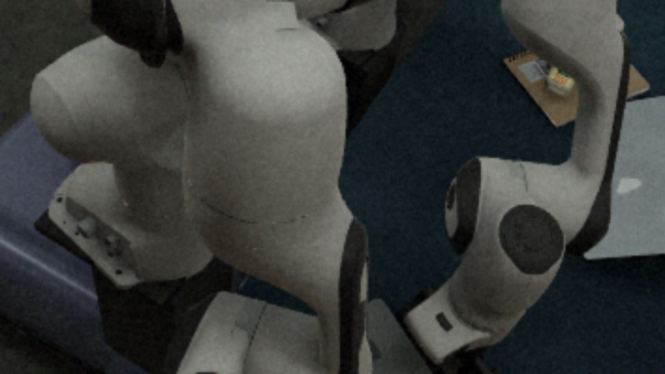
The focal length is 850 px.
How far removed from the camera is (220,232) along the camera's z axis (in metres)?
0.589

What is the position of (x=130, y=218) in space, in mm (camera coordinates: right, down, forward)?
(-239, 38, 1019)

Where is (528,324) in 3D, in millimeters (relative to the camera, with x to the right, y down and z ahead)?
(271, 189, 1164)

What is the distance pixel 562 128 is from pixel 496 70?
0.482 ft

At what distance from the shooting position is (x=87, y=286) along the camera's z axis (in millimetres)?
1456

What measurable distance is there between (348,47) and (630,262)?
1.781 ft

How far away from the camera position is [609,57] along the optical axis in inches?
32.86

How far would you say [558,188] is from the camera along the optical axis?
2.980ft

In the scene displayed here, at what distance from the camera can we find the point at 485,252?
844 millimetres

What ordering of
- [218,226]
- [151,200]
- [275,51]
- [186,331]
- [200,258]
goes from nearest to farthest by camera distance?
[275,51], [218,226], [186,331], [151,200], [200,258]

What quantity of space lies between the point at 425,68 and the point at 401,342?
0.489m

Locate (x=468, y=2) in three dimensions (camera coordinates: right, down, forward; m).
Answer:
(0.237, -0.320, 1.483)

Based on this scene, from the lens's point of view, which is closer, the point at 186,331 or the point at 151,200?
the point at 186,331

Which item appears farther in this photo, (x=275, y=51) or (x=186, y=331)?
(x=186, y=331)

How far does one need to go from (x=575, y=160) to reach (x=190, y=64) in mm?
529

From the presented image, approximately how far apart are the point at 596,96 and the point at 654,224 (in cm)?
37.4

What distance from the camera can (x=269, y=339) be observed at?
75.9 cm

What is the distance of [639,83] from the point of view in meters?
1.430

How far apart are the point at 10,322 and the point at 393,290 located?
0.844m

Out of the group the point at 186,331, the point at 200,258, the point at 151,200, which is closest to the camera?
the point at 186,331

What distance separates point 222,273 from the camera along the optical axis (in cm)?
123.1

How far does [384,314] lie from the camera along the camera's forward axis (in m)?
1.124
